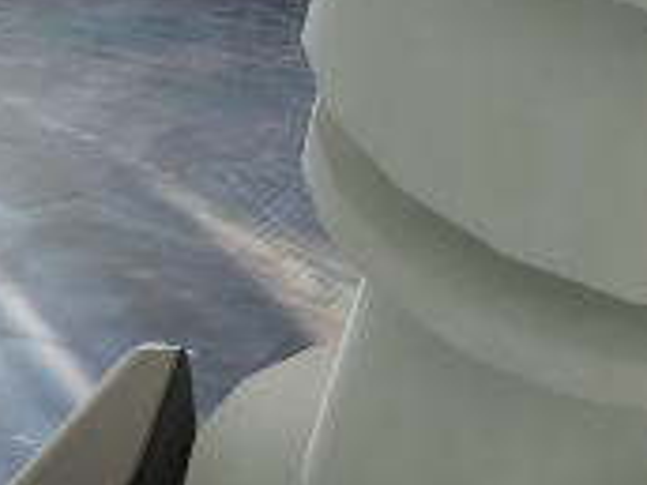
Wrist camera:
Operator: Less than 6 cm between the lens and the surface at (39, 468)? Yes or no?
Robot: no
